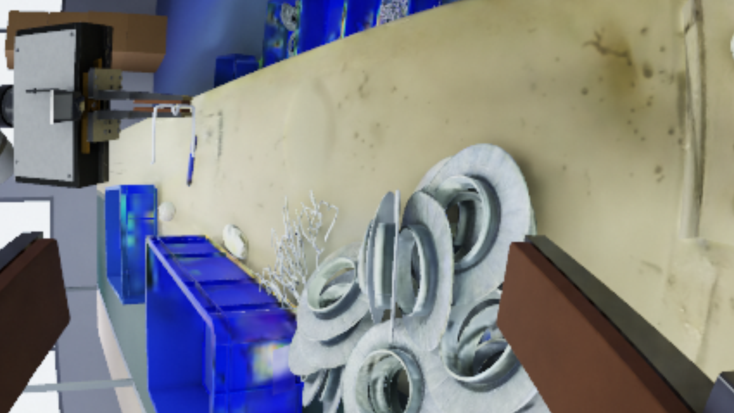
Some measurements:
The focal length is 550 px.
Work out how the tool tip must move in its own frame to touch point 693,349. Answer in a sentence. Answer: Move 10 in right, 5 in down and 6 in forward.
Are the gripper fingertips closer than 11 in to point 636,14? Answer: nope
